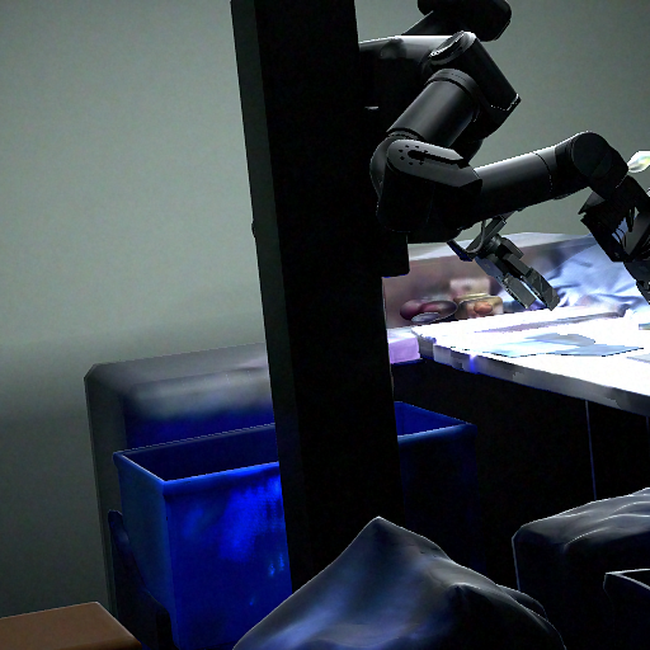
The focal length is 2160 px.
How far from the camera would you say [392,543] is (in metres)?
2.737

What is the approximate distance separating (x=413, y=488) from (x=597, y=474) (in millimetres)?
397

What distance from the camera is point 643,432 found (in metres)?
4.526

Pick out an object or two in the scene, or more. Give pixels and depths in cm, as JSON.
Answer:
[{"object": "white flat slab", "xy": [523, 324], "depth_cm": 414.2}]

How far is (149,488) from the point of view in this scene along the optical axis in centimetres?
393.7

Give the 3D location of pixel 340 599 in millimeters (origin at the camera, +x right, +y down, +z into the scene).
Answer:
(20, 340, 2671)

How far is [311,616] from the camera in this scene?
8.742 ft

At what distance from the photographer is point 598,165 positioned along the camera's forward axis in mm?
3098

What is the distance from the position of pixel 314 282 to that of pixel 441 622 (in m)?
0.961

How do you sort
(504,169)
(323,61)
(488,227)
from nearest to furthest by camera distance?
(504,169) → (323,61) → (488,227)

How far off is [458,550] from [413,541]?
1.273m

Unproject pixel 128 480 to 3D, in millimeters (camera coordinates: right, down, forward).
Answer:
(-373, 296, 4106)

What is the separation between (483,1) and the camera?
343.8 cm

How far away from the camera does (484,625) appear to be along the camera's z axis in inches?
100.51

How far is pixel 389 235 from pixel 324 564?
532mm

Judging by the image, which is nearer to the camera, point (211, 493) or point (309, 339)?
point (309, 339)

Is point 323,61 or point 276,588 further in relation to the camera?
point 276,588

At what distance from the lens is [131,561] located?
413.1cm
